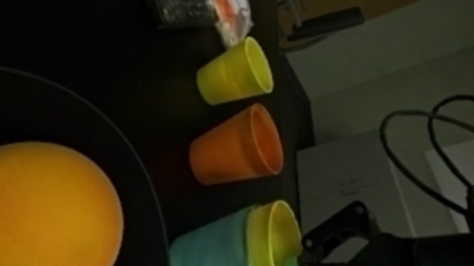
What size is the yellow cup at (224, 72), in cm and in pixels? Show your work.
Real span ≈ 10.5 cm
Endpoints: (196, 80), (267, 62)
Span in the image = sqrt((267 - 196)^2 + (80 - 62)^2) = 73 px
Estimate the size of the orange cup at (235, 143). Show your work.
Real span ≈ 10.6 cm
Endpoints: (189, 151), (278, 136)
Span in the image = sqrt((278 - 189)^2 + (151 - 136)^2) = 90 px
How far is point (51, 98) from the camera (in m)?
0.157
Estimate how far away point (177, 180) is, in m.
0.359
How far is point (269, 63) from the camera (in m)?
0.840
